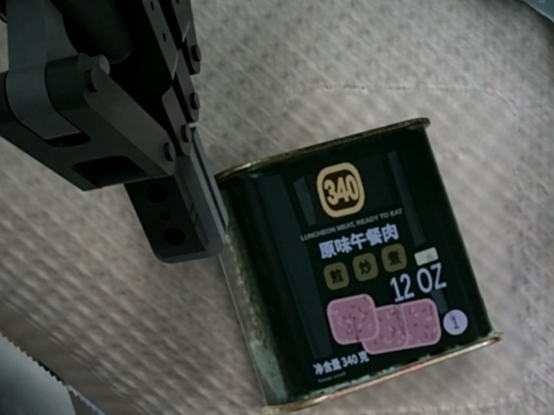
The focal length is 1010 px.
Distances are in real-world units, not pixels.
| Euclidean the point at <457, 319>–the point at <460, 295> | 0.9 cm |
| Euclidean the point at <61, 174>–the point at <95, 140> | 2.3 cm |
| Euclidean the point at <24, 16>–the point at <97, 76> | 2.1 cm |
| sensor-to-point at <315, 207> distance | 37.1 cm |
